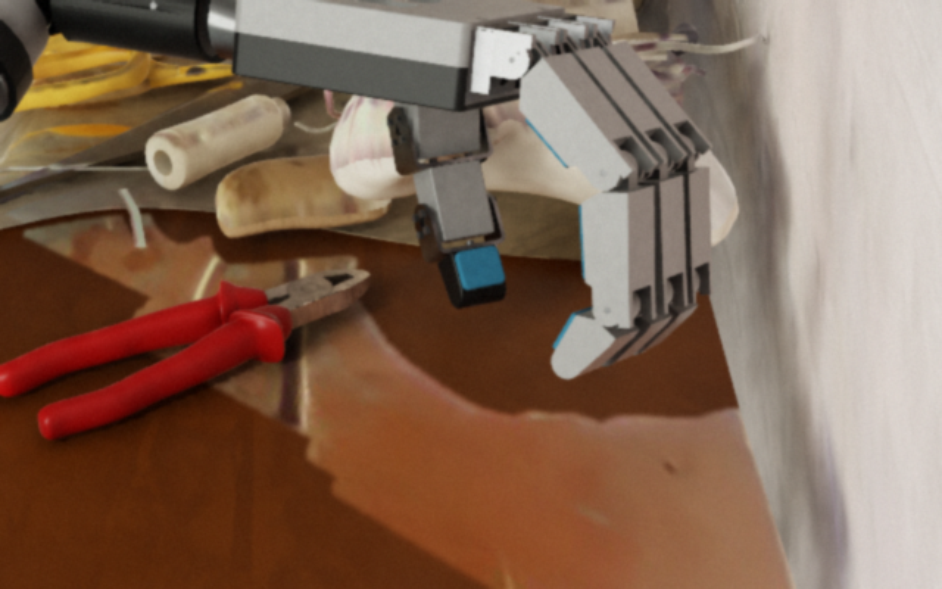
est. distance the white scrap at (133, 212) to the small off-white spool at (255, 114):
0.3 ft
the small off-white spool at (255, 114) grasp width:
0.1 ft
